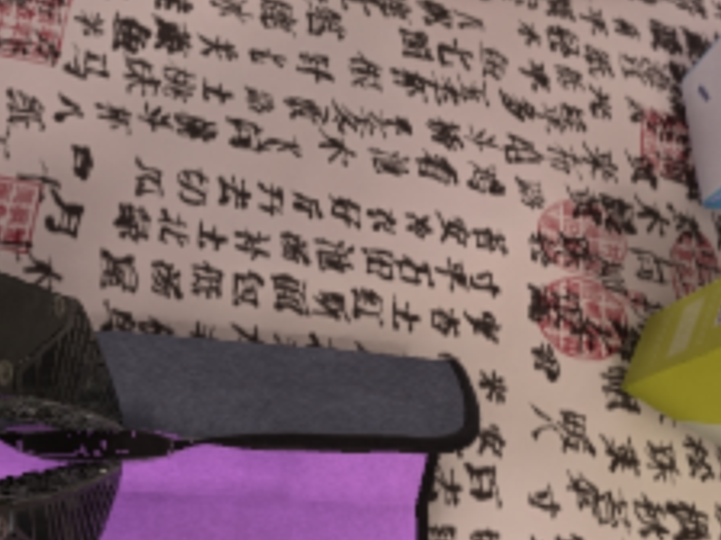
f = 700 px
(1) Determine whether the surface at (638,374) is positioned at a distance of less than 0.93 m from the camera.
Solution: Yes.
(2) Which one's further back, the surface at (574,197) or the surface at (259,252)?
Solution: My answer is the surface at (574,197).
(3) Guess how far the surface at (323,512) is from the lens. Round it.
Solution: Maybe 0.31 m.
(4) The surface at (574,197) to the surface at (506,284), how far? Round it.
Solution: ~0.07 m
